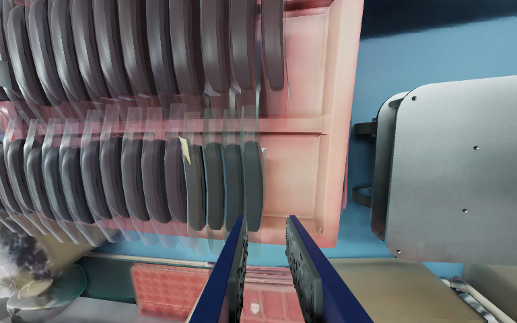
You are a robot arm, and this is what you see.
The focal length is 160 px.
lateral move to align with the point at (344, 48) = right: 3 in
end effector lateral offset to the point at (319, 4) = right: 2 in
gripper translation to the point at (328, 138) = right: 3 in, up: 3 in and forward: 2 in
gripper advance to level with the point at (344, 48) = 2 in
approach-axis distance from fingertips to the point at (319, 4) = 2 in
